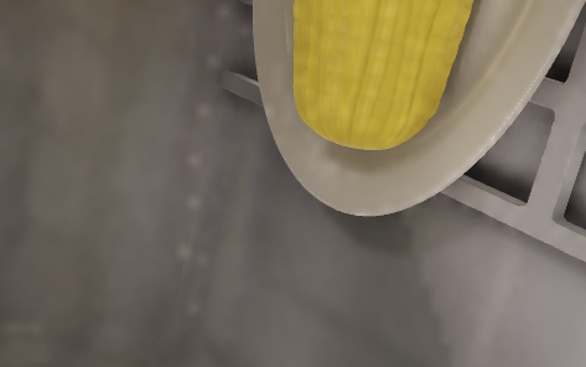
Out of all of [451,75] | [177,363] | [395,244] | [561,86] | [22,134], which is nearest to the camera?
[561,86]

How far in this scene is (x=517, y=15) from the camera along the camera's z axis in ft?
0.72

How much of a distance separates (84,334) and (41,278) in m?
0.03

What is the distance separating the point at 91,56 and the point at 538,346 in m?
0.17

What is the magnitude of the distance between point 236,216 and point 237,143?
0.090 ft

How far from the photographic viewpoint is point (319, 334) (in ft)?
0.97

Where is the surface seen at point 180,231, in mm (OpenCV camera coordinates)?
(-44, 19, 341)

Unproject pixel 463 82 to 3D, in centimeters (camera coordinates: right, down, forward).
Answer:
(4.6, -2.7, 23.4)

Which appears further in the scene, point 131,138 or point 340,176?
point 131,138

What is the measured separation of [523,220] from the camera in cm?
22.5

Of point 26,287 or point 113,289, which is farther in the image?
point 113,289

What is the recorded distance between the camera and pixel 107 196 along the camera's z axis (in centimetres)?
32.1

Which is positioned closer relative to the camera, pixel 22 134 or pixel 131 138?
pixel 22 134

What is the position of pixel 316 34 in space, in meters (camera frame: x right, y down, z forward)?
(0.006, -0.037, 0.219)

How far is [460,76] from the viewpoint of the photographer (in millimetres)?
236

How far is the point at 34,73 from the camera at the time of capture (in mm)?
290

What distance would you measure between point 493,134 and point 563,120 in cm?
2.1

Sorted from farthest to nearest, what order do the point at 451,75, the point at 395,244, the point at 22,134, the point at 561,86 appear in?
the point at 22,134 > the point at 395,244 > the point at 451,75 > the point at 561,86

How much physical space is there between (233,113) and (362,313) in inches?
3.70

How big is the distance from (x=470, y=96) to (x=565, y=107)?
0.078 feet

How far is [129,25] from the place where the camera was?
305 millimetres

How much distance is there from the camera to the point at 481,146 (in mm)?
211

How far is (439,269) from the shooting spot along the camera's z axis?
0.26 metres
